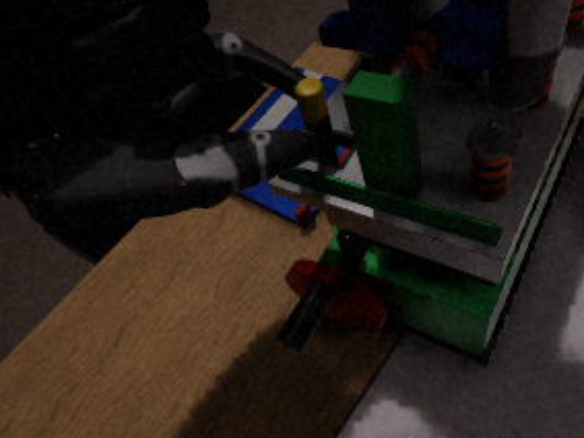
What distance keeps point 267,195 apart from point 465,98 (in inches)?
7.94

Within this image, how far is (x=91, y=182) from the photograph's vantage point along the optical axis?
152mm

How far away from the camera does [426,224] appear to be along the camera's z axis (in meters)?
0.164

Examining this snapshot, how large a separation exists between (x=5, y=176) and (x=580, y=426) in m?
0.288

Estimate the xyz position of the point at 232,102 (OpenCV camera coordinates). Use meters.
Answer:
(-0.094, -0.198, 0.788)

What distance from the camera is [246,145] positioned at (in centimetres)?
16.7

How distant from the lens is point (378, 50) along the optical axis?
17.5 cm

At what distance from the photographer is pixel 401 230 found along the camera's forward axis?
0.557 feet

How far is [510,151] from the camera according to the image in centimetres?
14.0

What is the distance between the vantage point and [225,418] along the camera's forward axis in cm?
28.2

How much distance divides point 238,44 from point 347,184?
81 millimetres

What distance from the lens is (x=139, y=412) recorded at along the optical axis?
305 mm

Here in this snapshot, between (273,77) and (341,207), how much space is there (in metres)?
0.067

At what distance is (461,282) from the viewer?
21.7cm

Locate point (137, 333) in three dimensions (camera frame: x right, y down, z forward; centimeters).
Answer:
(-11.5, 8.9, 34.4)

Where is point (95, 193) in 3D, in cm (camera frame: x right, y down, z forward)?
(-6.2, -0.8, 15.1)

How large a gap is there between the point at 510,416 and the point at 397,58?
0.204m
